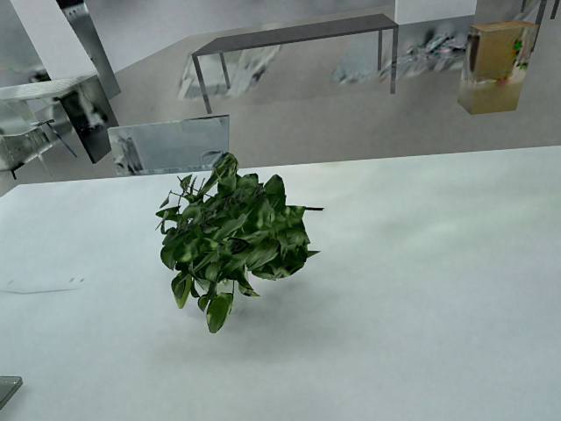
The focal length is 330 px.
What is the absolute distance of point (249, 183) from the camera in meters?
0.68

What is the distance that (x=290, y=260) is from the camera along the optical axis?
0.58 metres

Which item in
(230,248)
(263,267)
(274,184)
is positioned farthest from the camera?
(274,184)

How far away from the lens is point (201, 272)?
24.06 inches

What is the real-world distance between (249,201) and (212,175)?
0.14 metres

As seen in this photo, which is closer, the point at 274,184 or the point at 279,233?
the point at 279,233

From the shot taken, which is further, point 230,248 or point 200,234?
point 200,234

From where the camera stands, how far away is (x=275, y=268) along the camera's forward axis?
58.8 centimetres

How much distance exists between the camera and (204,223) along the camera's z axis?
547 millimetres

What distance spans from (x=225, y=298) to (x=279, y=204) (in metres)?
0.20

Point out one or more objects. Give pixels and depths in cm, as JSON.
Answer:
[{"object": "green plant", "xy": [232, 244], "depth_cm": 53.6}]

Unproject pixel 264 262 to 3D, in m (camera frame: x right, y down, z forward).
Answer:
(-0.027, 0.086, 0.547)

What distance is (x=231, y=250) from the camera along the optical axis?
534 mm

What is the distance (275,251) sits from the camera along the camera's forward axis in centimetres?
55.1

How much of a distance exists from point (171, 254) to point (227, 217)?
0.13 m

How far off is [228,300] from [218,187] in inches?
9.79

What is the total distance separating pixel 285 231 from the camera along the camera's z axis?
582mm

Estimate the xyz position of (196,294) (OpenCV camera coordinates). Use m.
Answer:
(-0.153, 0.153, 0.607)
